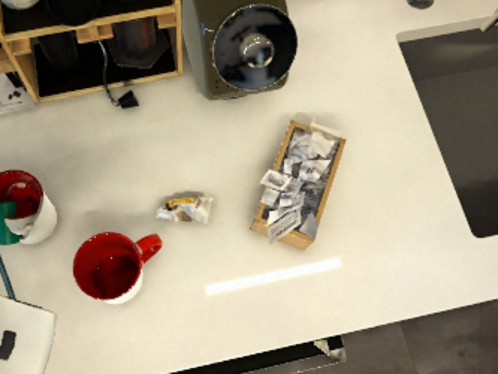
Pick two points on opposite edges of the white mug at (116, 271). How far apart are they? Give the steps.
True span ≈ 9.5 cm
Endpoints: (116, 303), (118, 233)
Apparent span = √((118 - 116)² + (303 - 233)²) = 70 px
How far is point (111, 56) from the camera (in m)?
0.931
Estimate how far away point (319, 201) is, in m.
0.817
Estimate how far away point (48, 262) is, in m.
0.822
